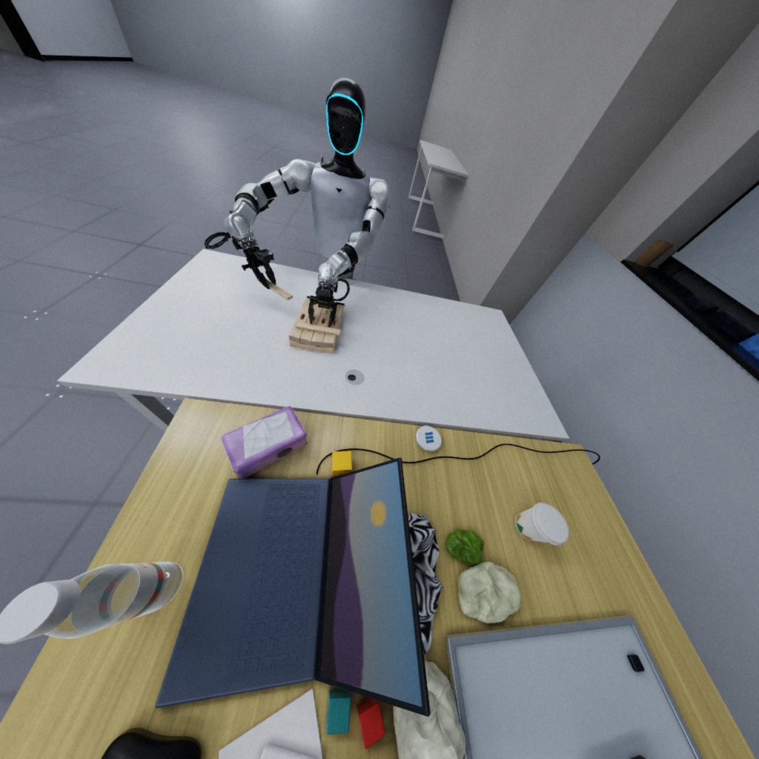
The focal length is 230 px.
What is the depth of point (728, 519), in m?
0.910
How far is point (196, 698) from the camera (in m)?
0.307
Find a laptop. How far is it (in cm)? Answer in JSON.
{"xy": [296, 582], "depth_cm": 39.4}
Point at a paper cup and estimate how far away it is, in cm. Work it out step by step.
Pixel: (545, 516)
Edges: (539, 541), (546, 504)
Size in the image = √((546 - 539)² + (541 - 504)²) = 38 px
True size ≈ 8.1 cm
Depth = focal length · true size / size in the image = 230 · 8.1 / 38 = 49.0 cm
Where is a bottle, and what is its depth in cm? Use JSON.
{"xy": [39, 605], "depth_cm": 20.2}
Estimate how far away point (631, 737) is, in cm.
37.0
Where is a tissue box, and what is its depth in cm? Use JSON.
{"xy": [236, 449], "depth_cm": 46.0}
